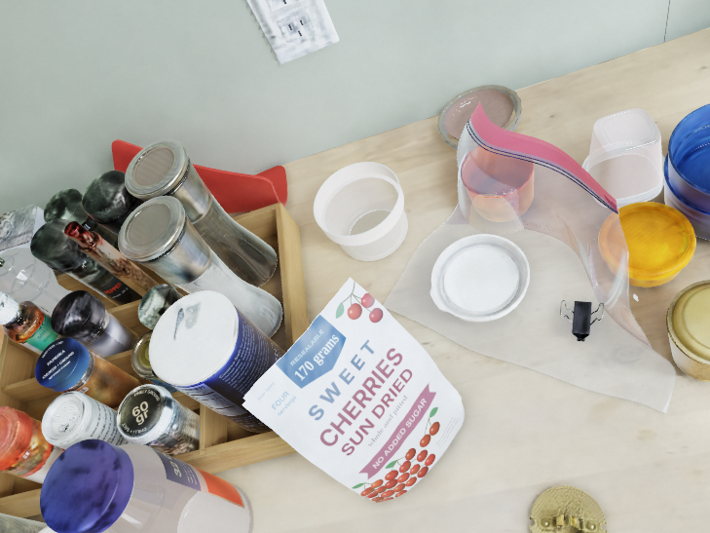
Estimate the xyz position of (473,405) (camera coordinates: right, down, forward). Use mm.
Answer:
(108, 126, 567)

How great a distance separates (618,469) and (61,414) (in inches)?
18.96

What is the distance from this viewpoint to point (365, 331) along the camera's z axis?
482mm

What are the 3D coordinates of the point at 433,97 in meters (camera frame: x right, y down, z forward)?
(0.093, -0.200, 0.742)

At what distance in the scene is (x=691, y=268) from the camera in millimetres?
566

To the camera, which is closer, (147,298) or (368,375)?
(368,375)

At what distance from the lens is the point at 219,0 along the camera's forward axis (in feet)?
1.977

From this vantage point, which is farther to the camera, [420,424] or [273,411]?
[420,424]

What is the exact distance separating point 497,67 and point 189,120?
0.358 meters

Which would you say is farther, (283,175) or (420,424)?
(283,175)

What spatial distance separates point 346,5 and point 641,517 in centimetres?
52.9

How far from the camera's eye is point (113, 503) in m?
0.418

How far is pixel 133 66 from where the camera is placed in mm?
650

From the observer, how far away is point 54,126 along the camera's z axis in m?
0.700

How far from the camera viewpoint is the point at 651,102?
2.194ft

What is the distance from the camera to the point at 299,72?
2.248 feet

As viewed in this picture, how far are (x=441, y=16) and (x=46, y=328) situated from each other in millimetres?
522
